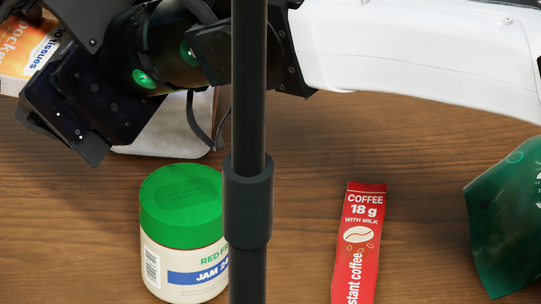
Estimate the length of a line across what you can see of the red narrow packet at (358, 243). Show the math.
Real size ≈ 3.3 cm
Opposite edges: (337, 241), (379, 246)
Size in the image = √((379 − 337)² + (246 − 241)²) = 42 px
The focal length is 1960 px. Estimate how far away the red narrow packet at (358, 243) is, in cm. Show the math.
Distance from the camera = focal length × real size ÷ size in the image = 1960 × 3.3 ÷ 42 = 154.0 cm
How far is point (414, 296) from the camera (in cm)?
145.5
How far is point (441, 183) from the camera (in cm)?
154.7
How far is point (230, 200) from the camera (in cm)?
82.5
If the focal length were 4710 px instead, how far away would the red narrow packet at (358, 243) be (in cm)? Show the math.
Distance from the camera = focal length × real size ÷ size in the image = 4710 × 3.3 ÷ 42 = 370.1 cm
